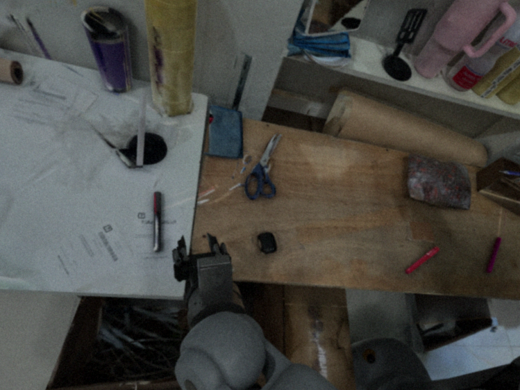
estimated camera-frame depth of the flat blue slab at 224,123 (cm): 82.6
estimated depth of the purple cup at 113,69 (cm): 71.0
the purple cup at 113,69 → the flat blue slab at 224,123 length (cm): 26.9
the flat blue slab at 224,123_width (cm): 9.0
